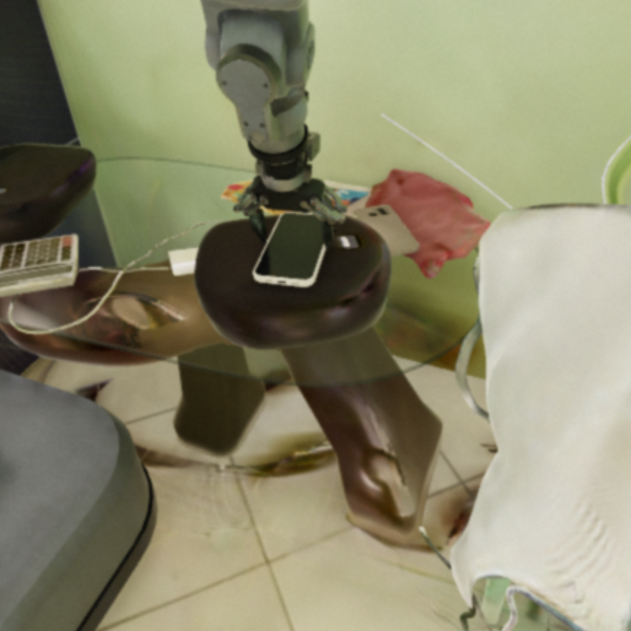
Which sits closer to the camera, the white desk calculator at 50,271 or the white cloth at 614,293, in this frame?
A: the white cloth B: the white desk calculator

A

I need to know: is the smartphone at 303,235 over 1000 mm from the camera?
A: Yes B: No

B

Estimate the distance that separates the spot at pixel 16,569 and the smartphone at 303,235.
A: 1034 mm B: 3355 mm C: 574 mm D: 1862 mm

C

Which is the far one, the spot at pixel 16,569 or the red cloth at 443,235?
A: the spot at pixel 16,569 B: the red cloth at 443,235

B

